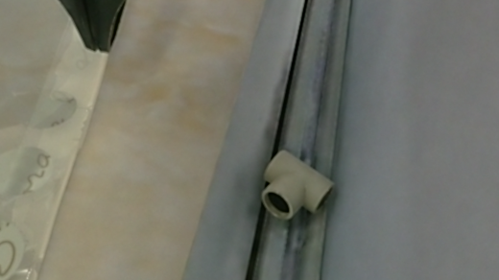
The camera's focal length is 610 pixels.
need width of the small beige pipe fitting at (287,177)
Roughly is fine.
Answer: Just about 3 centimetres.
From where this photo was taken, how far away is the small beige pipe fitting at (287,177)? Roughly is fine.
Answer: Roughly 32 centimetres.
